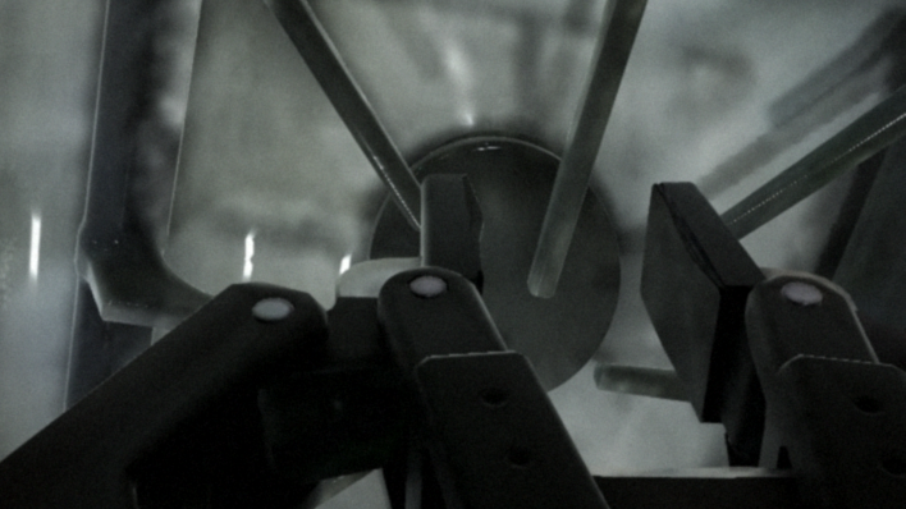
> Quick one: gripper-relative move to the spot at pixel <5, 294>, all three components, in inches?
Should be 5.3 inches left, 2.5 inches down and 3.8 inches forward.
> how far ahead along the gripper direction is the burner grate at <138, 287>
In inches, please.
3.0 inches along the approach axis.
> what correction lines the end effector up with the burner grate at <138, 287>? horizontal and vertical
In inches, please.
The offset is 3.6 inches left and 2.0 inches down.
